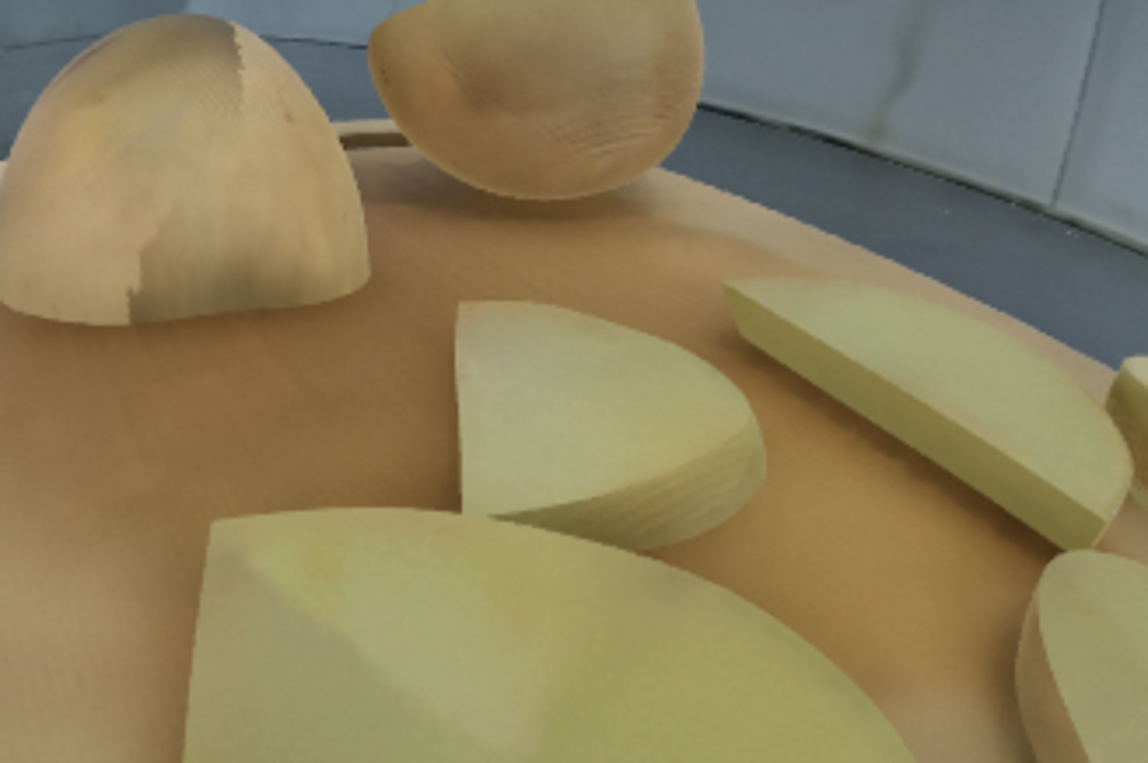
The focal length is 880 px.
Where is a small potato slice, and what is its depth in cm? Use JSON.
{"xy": [551, 453], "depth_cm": 6.8}
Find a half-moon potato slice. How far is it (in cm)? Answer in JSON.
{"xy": [1048, 442], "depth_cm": 7.7}
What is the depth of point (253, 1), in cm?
63.8
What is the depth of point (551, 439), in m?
0.070
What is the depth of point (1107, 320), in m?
0.194
